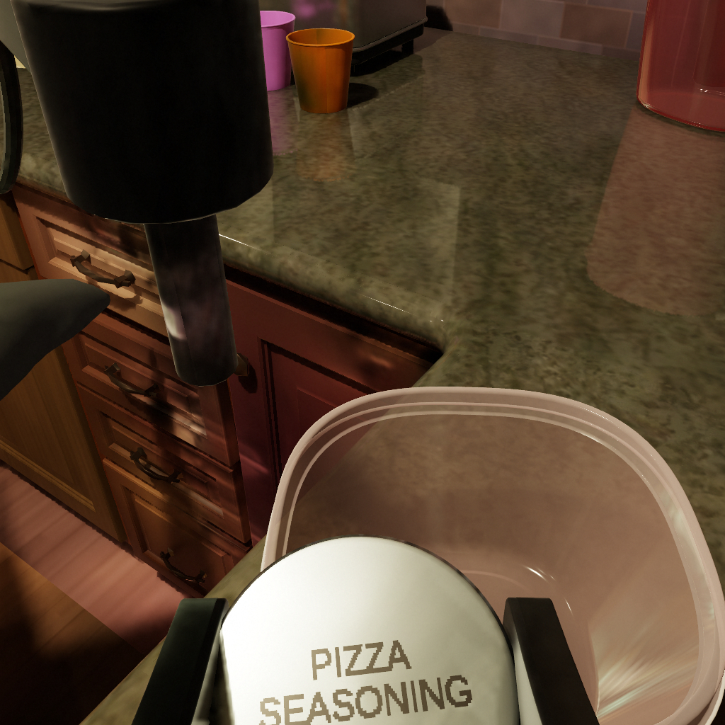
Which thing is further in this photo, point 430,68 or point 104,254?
point 430,68

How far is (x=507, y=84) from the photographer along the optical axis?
95.6 centimetres

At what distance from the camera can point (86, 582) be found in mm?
1423

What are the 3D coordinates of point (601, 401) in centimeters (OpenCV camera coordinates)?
(15.4, 2.5, 45.9)

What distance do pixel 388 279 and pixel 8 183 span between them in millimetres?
350

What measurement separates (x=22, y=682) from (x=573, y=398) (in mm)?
1220

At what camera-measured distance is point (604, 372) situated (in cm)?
48.2

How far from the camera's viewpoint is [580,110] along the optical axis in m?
0.875

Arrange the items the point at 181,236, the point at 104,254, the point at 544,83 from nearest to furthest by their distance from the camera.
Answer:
the point at 181,236
the point at 104,254
the point at 544,83

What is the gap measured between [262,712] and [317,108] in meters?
0.855

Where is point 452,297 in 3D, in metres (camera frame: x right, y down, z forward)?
(0.070, -0.050, 0.554)

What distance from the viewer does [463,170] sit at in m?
0.739

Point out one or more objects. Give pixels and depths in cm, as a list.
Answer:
- orange cup [327,93]: 85.6 cm

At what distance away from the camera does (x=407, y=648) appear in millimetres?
99

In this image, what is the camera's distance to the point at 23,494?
1.604 metres

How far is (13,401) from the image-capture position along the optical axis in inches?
50.37

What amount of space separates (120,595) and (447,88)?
110.8cm

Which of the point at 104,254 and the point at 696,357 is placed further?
the point at 104,254
